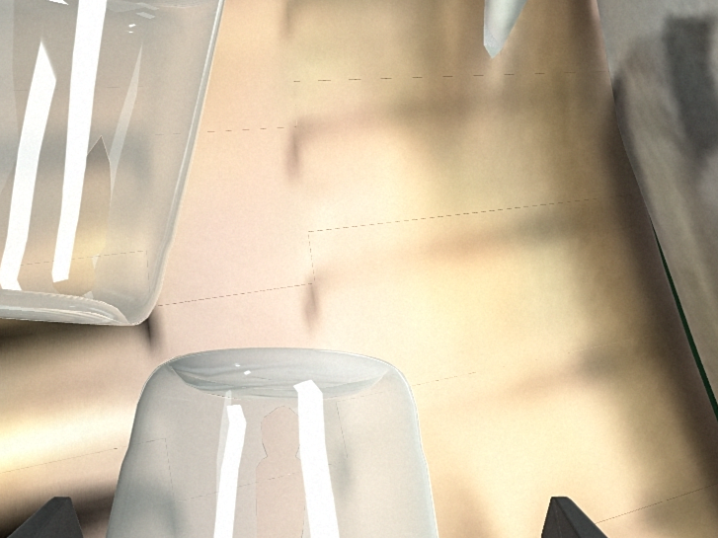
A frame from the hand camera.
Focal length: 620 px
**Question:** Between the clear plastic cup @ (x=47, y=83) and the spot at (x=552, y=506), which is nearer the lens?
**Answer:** the clear plastic cup @ (x=47, y=83)

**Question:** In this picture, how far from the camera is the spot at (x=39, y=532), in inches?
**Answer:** 4.1 inches

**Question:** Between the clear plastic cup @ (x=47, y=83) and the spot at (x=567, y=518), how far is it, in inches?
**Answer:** 4.4 inches

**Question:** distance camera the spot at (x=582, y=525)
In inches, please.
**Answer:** 4.3 inches

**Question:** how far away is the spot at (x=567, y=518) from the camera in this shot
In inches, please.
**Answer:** 4.4 inches

